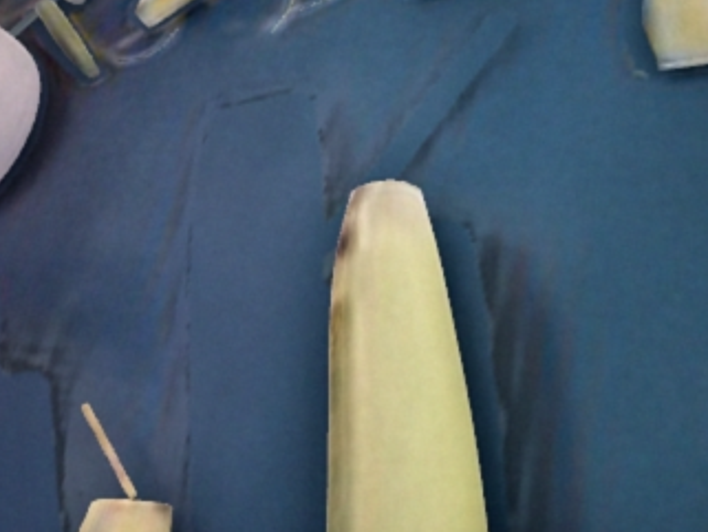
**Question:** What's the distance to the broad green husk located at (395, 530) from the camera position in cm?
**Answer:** 10.2

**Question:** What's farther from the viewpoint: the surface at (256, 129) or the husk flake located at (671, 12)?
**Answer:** surface at (256, 129)

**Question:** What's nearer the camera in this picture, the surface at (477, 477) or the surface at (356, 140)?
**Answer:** surface at (477, 477)

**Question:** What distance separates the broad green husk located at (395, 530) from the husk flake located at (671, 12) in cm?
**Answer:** 12.0

